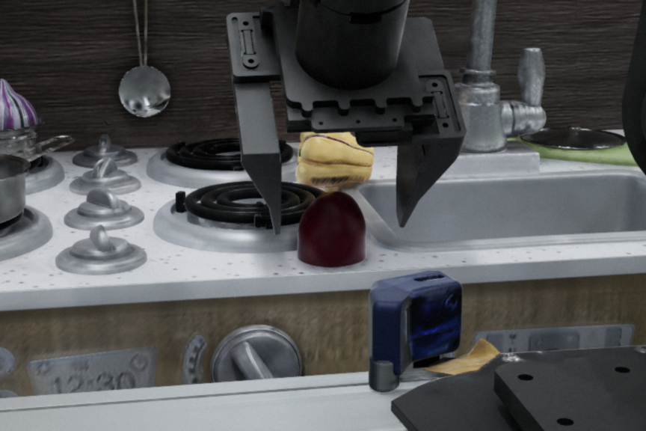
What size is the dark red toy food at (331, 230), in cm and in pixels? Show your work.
True size ≈ 4.5 cm
Endpoints: (331, 191), (331, 267)
Size in pixels = 267 − 191 = 76 px
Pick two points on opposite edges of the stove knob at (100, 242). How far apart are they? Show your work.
True size ≈ 3.2 cm
Endpoints: (75, 242), (128, 242)
Size in pixels = 128 − 75 = 53 px
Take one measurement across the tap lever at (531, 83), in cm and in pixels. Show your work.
True size ≈ 4.6 cm
Endpoints: (531, 47), (531, 105)
Size in pixels = 105 − 47 = 58 px
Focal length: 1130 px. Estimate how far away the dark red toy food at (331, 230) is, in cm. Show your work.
Distance = focal length × true size ÷ size in pixels = 1130 × 4.5 ÷ 76 = 66.9 cm
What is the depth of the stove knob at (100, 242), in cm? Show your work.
Distance = focal length × true size ÷ size in pixels = 1130 × 3.2 ÷ 53 = 68.2 cm
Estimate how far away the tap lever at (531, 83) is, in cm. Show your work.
Distance = focal length × true size ÷ size in pixels = 1130 × 4.6 ÷ 58 = 89.6 cm
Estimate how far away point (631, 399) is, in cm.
41.7
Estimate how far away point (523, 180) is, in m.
0.87
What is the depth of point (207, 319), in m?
0.66
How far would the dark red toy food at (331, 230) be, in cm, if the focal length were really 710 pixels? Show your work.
Distance = focal length × true size ÷ size in pixels = 710 × 4.5 ÷ 76 = 42.0 cm
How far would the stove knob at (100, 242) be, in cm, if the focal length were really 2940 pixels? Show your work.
Distance = focal length × true size ÷ size in pixels = 2940 × 3.2 ÷ 53 = 177.5 cm
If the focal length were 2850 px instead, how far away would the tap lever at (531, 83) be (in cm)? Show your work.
Distance = focal length × true size ÷ size in pixels = 2850 × 4.6 ÷ 58 = 226.0 cm
